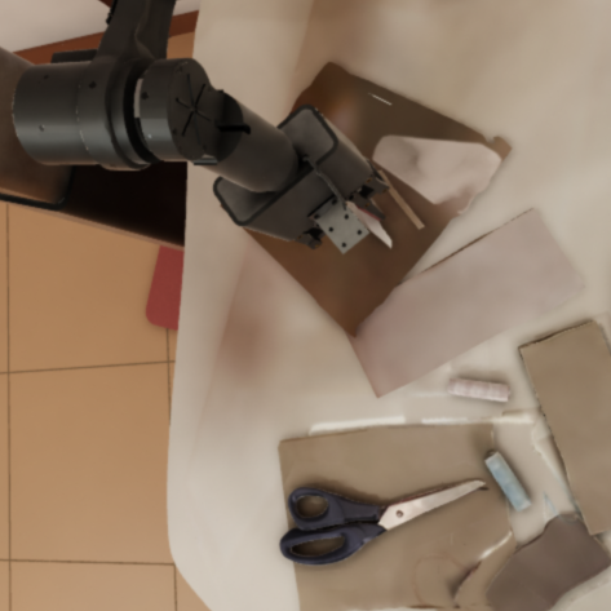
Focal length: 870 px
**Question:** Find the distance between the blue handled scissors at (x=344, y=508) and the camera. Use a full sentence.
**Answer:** Relative to the camera, the blue handled scissors at (x=344, y=508) sits at a depth of 83.7 centimeters.

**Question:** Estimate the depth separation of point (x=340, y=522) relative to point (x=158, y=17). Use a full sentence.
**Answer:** The depth of point (x=340, y=522) exceeds that of point (x=158, y=17) by 32.2 centimeters.

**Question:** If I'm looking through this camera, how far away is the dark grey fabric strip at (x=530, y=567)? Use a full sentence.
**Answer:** Seen from the camera, the dark grey fabric strip at (x=530, y=567) lies at a depth of 78.3 centimeters.

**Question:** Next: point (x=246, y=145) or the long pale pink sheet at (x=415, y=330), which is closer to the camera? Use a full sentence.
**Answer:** For point (x=246, y=145) versus the long pale pink sheet at (x=415, y=330), closer to the camera is point (x=246, y=145).

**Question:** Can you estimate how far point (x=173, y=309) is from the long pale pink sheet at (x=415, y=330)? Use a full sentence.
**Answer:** Going straight from the long pale pink sheet at (x=415, y=330) to point (x=173, y=309) covers 102.6 centimeters.

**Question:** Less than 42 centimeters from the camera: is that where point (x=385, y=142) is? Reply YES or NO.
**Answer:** NO

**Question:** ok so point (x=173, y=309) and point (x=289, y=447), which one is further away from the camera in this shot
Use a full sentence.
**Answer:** Of point (x=173, y=309) and point (x=289, y=447), the one farther from the camera is point (x=173, y=309).

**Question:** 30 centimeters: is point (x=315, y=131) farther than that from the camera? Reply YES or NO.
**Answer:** YES

